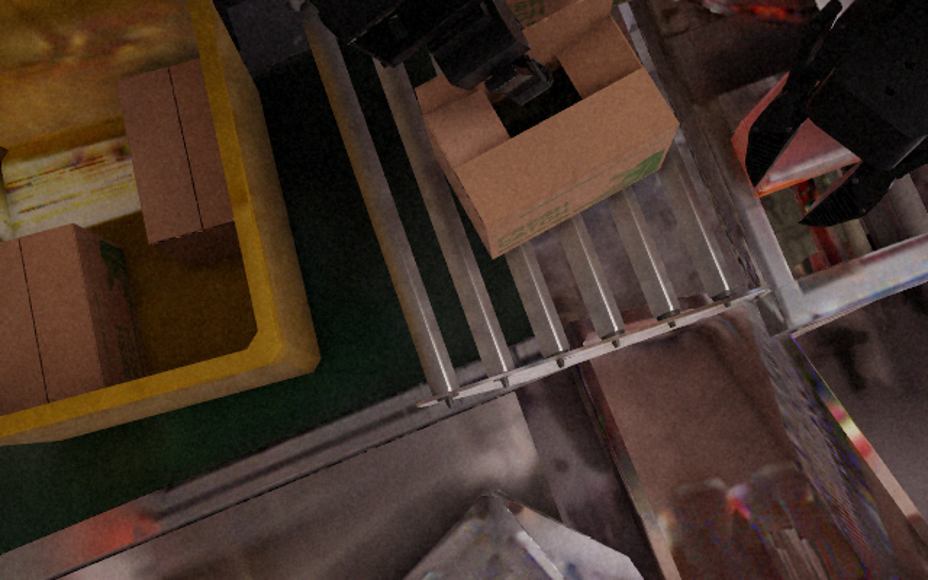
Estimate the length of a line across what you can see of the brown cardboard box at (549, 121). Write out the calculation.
Physical size ≈ 18.4 cm
Opposite edges: (446, 177), (646, 69)
Apparent size = sqrt((646 - 446)^2 + (177 - 69)^2) = 227 px
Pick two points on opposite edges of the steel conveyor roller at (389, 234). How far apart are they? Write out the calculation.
Physical size ≈ 39.8 cm
Opposite edges: (309, 7), (446, 392)
Apparent size = sqrt((446 - 309)^2 + (392 - 7)^2) = 409 px
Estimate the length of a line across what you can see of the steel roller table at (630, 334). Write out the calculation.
Physical size ≈ 32.0 cm
Opposite edges: (435, 404), (769, 285)
Apparent size = sqrt((769 - 435)^2 + (404 - 285)^2) = 355 px
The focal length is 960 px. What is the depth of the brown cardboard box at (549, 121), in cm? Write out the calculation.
Depth = focal length * physical size / apparent size = 960 * 18.4 / 227 = 77.8 cm
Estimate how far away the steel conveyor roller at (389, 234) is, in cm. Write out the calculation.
Depth = focal length * physical size / apparent size = 960 * 39.8 / 409 = 93.4 cm
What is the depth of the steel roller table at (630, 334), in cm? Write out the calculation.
Depth = focal length * physical size / apparent size = 960 * 32.0 / 355 = 86.5 cm
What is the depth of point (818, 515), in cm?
135.3
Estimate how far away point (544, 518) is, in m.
1.001
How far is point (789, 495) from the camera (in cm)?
136.0
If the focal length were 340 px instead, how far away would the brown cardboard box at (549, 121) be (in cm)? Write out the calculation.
Depth = focal length * physical size / apparent size = 340 * 18.4 / 227 = 27.6 cm
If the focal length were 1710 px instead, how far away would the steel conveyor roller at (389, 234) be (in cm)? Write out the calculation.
Depth = focal length * physical size / apparent size = 1710 * 39.8 / 409 = 166.4 cm
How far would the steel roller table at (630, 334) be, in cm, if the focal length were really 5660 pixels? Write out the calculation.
Depth = focal length * physical size / apparent size = 5660 * 32.0 / 355 = 510.2 cm
